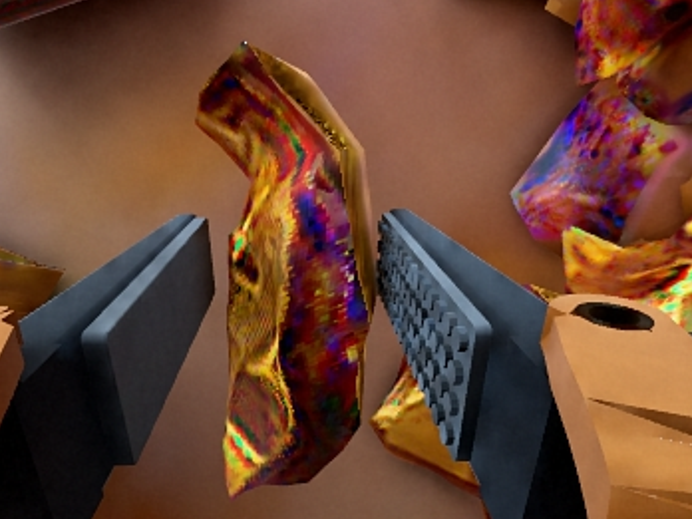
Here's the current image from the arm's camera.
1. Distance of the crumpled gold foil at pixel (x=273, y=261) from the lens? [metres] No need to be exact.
0.10
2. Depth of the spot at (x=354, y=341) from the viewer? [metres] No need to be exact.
0.10
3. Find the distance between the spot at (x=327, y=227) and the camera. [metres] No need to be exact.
0.10
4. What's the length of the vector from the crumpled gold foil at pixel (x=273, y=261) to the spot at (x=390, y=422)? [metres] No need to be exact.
0.11
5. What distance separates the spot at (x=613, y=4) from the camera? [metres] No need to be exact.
0.15
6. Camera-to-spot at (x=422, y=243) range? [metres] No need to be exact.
0.08
